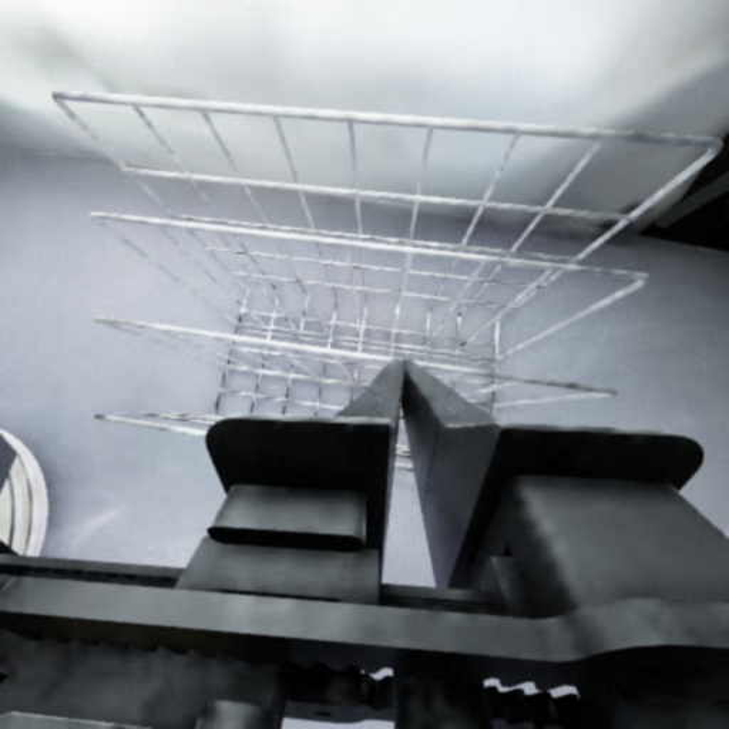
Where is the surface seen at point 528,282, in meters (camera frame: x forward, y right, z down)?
(0.238, 0.154, -0.077)

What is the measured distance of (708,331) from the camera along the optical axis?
22.2cm

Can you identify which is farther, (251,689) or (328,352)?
(328,352)

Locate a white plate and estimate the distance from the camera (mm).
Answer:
(33, 487), 186 mm

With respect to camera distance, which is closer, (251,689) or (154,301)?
(251,689)

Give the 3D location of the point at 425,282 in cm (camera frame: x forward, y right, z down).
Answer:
(24.1, 5.8, -7.8)

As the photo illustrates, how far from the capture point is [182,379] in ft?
0.752

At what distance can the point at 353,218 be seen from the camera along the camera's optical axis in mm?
259

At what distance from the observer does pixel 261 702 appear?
3.0cm

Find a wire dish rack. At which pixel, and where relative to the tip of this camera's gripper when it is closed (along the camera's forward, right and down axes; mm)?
(365,118), offset (-23, -15, -88)

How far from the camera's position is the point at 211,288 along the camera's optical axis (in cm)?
24.8

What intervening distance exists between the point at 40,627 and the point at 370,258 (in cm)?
26.1

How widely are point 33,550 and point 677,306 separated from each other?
0.552m

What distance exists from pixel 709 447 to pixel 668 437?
0.296 metres

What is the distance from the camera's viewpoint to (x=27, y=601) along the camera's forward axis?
0.028 meters

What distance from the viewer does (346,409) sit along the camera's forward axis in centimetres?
6.4

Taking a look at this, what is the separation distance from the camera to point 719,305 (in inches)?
8.92

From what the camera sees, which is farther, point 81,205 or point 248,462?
point 81,205

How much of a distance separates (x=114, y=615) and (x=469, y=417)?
0.063 metres
